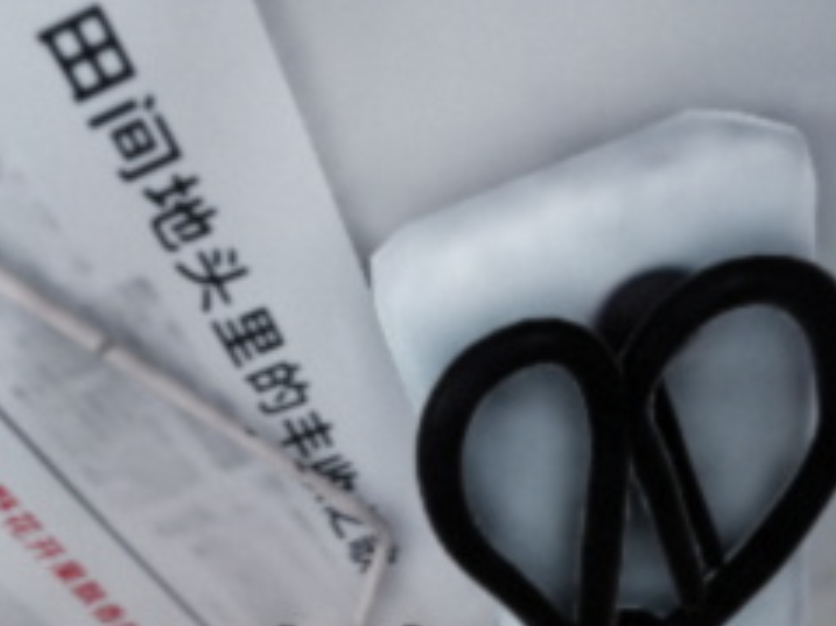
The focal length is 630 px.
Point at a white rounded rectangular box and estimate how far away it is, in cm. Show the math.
Pixel: (669, 215)
Endpoints: (388, 341), (811, 170)
Apparent size = sqrt((811 - 388)**2 + (341 - 170)**2) = 456 px
Real size ~ 7.5 cm
Depth = focal length * real size / apparent size = 630 * 7.5 / 456 = 10.4 cm
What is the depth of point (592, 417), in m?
0.12
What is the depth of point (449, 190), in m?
0.12
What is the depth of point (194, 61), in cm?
10.7
